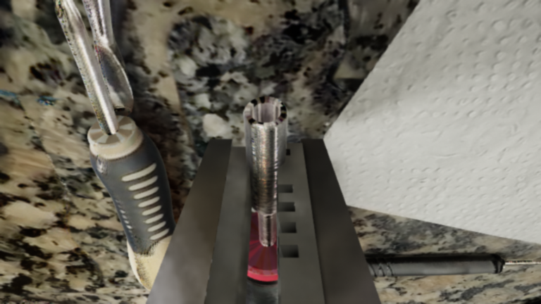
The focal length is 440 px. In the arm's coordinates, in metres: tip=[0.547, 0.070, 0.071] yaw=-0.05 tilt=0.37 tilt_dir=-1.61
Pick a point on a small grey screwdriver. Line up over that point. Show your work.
Small grey screwdriver: at (389, 268)
Spot straight below the gripper: (266, 91)
Offset right in the image ≈ 0.037 m
Offset up in the image ≈ -0.067 m
Image right, in the arm's axes = (cos(yaw), sin(yaw)) = (cos(-0.05), sin(-0.05)) = (0.999, -0.050)
Image up, in the arm's axes = (-sin(yaw), cos(yaw)) = (0.050, 0.999)
Move = offset right * image right + offset up * image up = 0.037 * (0.999, -0.050) + (-0.067) * (0.050, 0.999) = (0.034, -0.069) m
Goal = tip + move = (0.547, 0.070) + (0.034, -0.069) = (0.581, 0.001) m
Length of the move = sqrt(0.034^2 + (-0.069)^2) = 0.077 m
Lined up before moving (within 0.02 m)? 0.077 >= 0.02, so no
